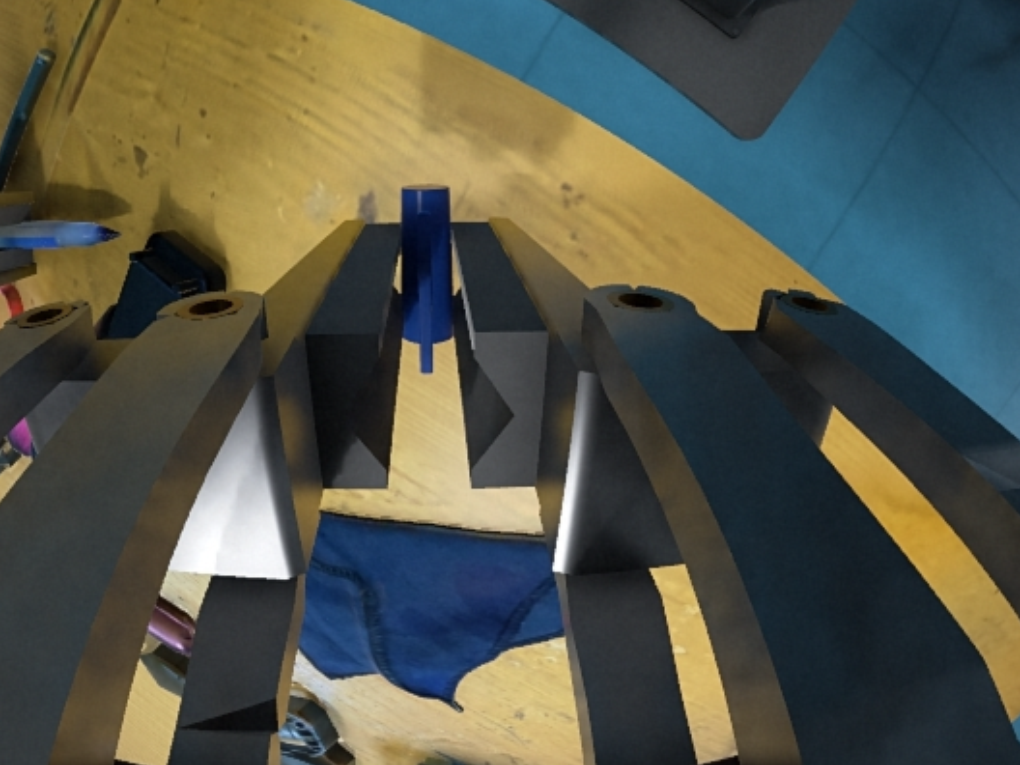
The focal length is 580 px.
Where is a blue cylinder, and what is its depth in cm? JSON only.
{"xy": [427, 219], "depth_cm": 10.2}
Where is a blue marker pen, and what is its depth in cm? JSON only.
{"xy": [10, 238], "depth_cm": 17.9}
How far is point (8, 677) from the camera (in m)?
0.01
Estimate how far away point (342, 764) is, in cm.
24.4
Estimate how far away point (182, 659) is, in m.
0.26
